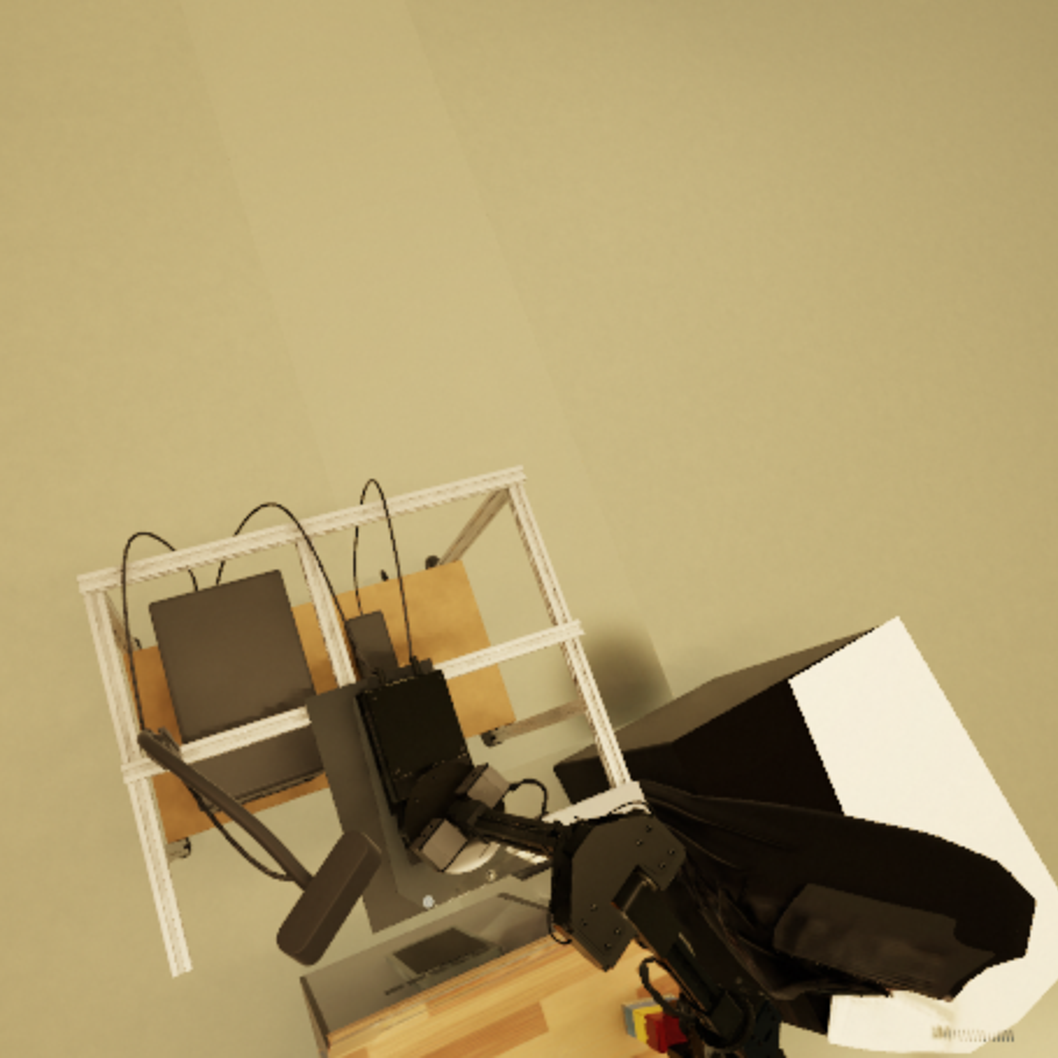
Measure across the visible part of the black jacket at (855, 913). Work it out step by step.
True size ≈ 44.5 cm
Edges: (681, 884), (1027, 943)
Size in pixels = √((1027 − 681)² + (943 − 884)²) = 351 px
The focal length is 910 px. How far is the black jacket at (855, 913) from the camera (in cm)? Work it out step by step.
Distance = focal length × true size / size in pixels = 910 × 44.5 / 351 = 115.4 cm
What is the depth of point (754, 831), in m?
1.12
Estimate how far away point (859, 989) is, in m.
1.11
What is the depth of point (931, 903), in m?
1.15
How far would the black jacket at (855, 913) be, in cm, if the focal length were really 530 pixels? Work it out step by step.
Distance = focal length × true size / size in pixels = 530 × 44.5 / 351 = 67.2 cm
